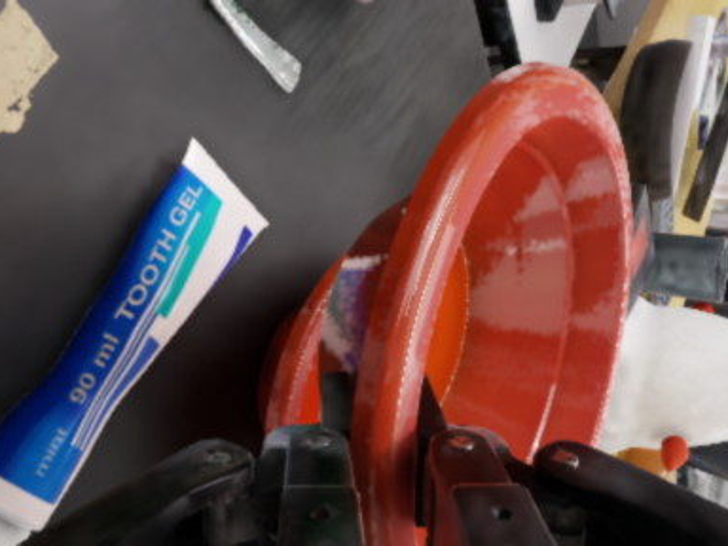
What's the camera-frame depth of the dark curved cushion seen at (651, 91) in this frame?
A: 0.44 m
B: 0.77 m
B
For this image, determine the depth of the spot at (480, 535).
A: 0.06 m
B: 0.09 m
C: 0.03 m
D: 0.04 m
B
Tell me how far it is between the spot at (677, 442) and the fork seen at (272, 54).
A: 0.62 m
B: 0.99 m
A
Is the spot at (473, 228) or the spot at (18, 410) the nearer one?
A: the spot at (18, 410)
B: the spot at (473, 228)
A
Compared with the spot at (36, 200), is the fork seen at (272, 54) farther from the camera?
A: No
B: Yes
B
